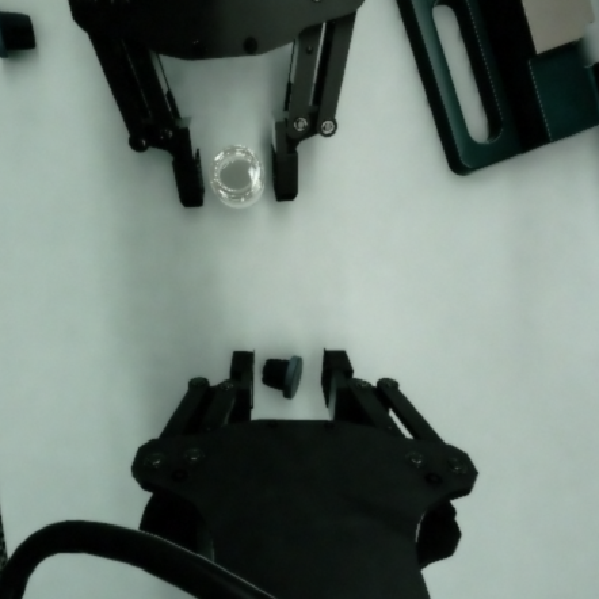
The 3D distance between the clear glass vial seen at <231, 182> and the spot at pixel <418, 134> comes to 8.2 cm.
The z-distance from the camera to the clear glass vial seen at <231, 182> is 19.3 cm.
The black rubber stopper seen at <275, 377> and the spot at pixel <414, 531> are 9.8 cm apart.
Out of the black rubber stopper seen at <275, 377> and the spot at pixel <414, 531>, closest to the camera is the spot at pixel <414, 531>.
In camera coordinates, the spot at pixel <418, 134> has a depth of 19.9 cm.
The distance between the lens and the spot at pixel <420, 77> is 19.6 cm.
